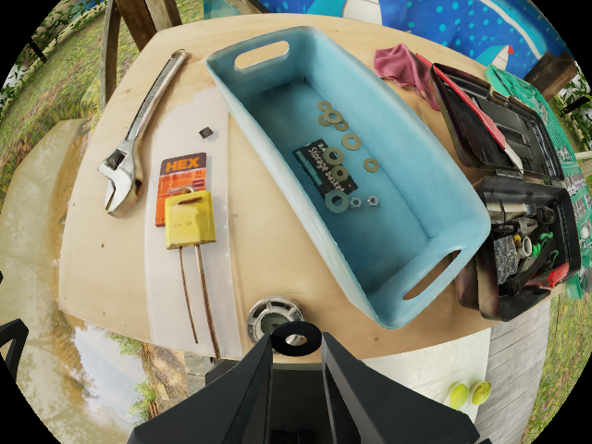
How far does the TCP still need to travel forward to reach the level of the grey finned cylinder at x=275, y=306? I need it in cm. 8.0 centimeters
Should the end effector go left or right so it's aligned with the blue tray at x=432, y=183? right
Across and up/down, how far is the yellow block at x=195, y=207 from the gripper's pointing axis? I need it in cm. left by 8.7 centimeters / up by 4.8 centimeters
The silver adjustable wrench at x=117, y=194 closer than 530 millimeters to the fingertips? yes
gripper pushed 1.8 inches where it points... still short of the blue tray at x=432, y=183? yes
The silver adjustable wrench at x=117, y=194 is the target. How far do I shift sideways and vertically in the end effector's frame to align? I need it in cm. left by 19.1 centimeters / up by 6.4 centimeters
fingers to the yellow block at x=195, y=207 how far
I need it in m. 0.145 meters
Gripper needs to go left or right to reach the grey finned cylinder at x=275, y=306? left
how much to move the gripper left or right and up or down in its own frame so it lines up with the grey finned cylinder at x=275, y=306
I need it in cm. left by 1.6 centimeters / down by 3.3 centimeters
